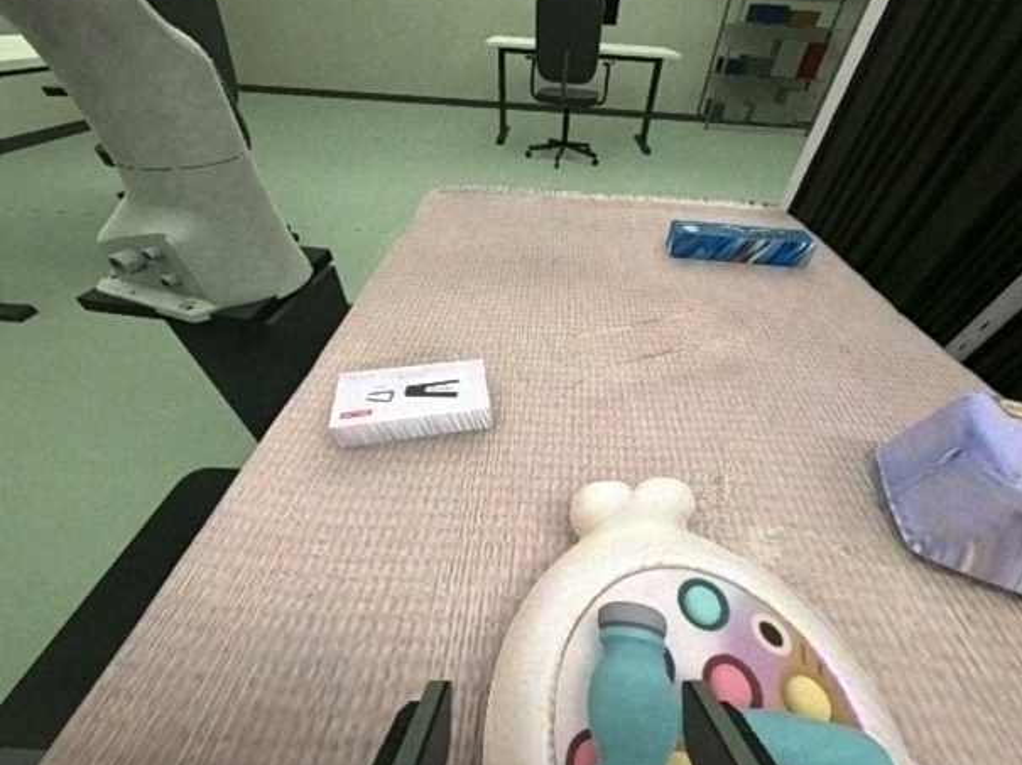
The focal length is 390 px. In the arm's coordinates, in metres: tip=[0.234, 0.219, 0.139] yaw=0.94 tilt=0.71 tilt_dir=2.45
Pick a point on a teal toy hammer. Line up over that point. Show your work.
Teal toy hammer: at (634, 639)
Where the gripper would land: (553, 723)
Gap right in the picture ≈ 0.032 m
Gap up in the picture ≈ 0.024 m
Picture right, in the arm's axes = (cos(yaw), sin(yaw)) = (cos(0.94), sin(0.94)) = (0.590, 0.808)
Picture up, in the arm's axes = (-sin(yaw), cos(yaw)) = (-0.808, 0.590)
Move = gap right * picture right + gap up * picture up = 0.032 * (0.590, 0.808) + 0.024 * (-0.808, 0.590) = (-0.001, 0.040) m
New position = tip + move = (0.234, 0.219) + (-0.001, 0.040) = (0.233, 0.259) m
Length of the move = sqrt((-0.001)^2 + 0.040^2) = 0.040 m
Lined up already (within 0.02 m)? 0.040 >= 0.02, so no
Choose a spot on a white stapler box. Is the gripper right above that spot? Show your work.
White stapler box: at (434, 401)
Where the gripper would land: (553, 723)
Gap right in the picture ≈ -0.093 m
Gap up in the picture ≈ 0.207 m
Picture right, in the arm's axes = (cos(yaw), sin(yaw)) = (cos(0.94), sin(0.94)) = (0.590, 0.808)
Picture up, in the arm's axes = (-sin(yaw), cos(yaw)) = (-0.808, 0.590)
Move = gap right * picture right + gap up * picture up = -0.093 * (0.590, 0.808) + 0.207 * (-0.808, 0.590) = (-0.222, 0.047) m
New position = tip + move = (0.234, 0.219) + (-0.222, 0.047) = (0.012, 0.266) m
Length of the move = sqrt((-0.222)^2 + 0.047^2) = 0.227 m
Lined up (within 0.02 m)? 0.227 >= 0.02, so no
